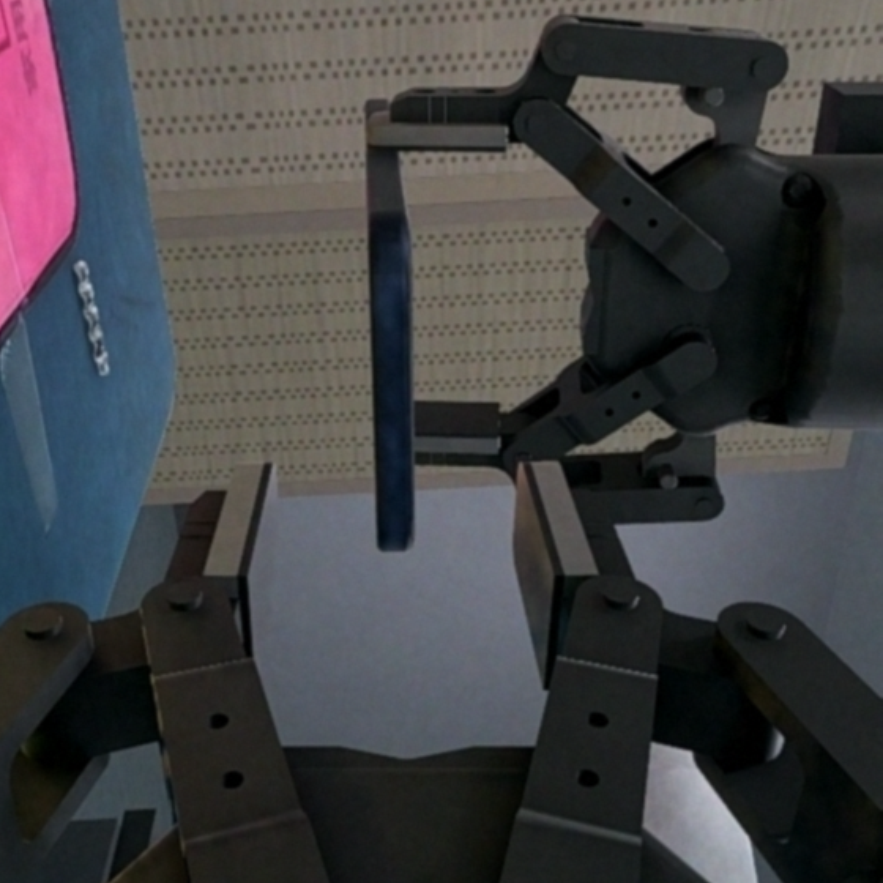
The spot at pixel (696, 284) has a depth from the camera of 27cm.
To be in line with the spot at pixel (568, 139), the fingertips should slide 5cm to the right.
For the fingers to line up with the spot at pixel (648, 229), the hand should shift 7cm to the right.
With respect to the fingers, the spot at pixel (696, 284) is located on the right.
